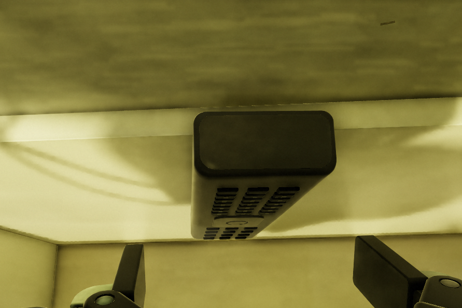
To face the surface at (27, 173) head-on, the hand should translate 11.3 centimetres left and 2.2 centimetres up.
The surface at (415, 168) sits 12.2 centimetres from the gripper's fingertips.
The surface at (27, 173) lies at roughly 21.8 centimetres from the camera.
